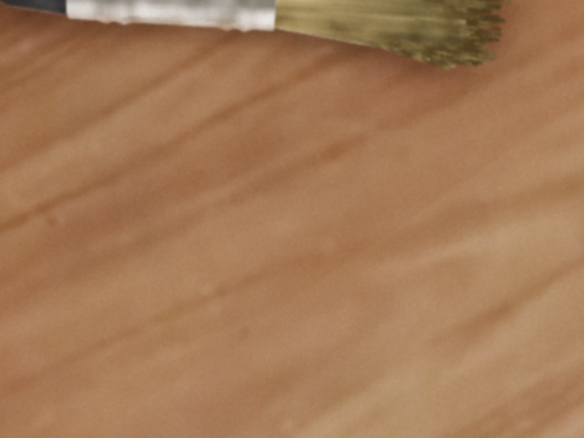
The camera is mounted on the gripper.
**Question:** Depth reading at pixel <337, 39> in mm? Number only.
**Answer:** 192

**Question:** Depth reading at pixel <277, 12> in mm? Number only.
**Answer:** 188

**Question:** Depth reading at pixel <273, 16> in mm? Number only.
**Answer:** 187

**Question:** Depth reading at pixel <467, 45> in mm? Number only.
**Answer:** 193

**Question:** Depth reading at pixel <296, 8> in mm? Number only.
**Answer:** 187

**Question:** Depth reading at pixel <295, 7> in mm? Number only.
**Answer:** 187

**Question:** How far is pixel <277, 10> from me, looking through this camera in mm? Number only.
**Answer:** 188

